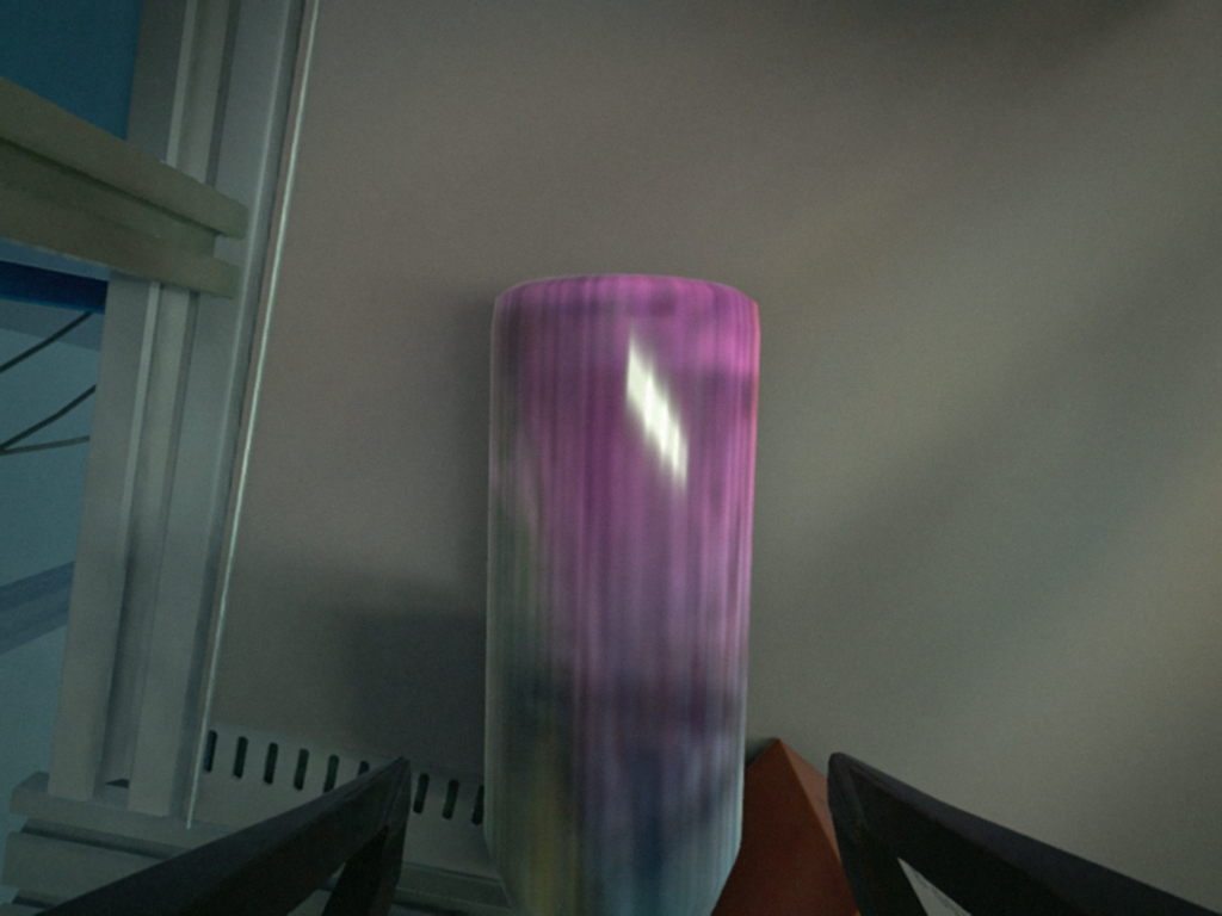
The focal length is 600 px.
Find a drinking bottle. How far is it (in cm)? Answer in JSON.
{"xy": [588, 400], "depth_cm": 12.9}
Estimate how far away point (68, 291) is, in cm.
70.7
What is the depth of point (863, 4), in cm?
18.5
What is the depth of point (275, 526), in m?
0.204
